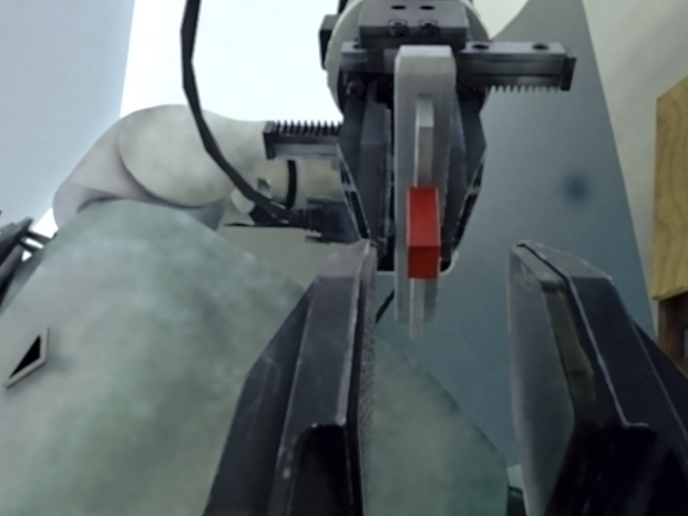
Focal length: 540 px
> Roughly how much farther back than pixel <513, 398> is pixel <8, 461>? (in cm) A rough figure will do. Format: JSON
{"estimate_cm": 11}
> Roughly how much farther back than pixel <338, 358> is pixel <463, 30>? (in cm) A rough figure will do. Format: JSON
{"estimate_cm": 11}
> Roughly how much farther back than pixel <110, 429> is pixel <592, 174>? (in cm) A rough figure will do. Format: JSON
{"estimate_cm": 164}
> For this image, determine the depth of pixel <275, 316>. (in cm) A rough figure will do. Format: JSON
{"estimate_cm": 26}
